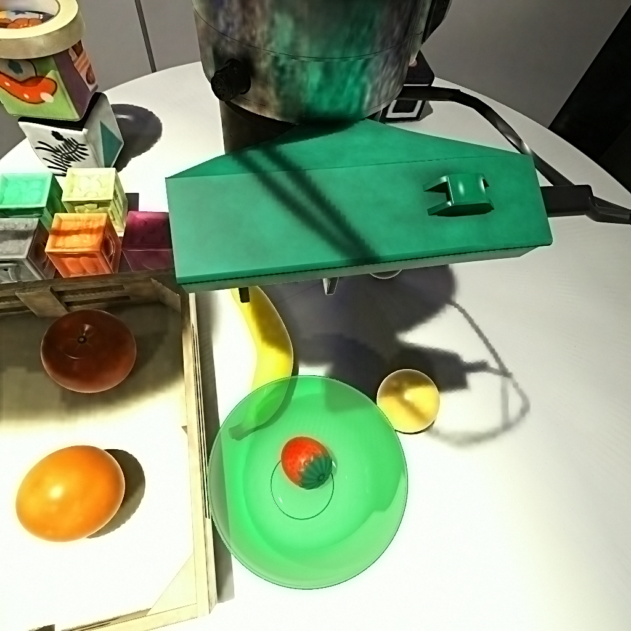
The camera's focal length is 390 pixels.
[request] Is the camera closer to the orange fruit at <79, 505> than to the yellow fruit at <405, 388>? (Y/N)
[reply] Y.
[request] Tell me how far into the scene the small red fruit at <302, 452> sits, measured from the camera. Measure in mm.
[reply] 337 mm.
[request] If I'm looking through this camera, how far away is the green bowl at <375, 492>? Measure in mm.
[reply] 335 mm.
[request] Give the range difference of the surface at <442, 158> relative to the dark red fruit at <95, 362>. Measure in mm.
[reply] -188 mm.
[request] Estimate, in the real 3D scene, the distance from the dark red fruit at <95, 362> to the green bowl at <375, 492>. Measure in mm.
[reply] 259 mm.
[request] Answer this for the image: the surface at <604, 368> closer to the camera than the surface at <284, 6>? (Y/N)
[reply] N.
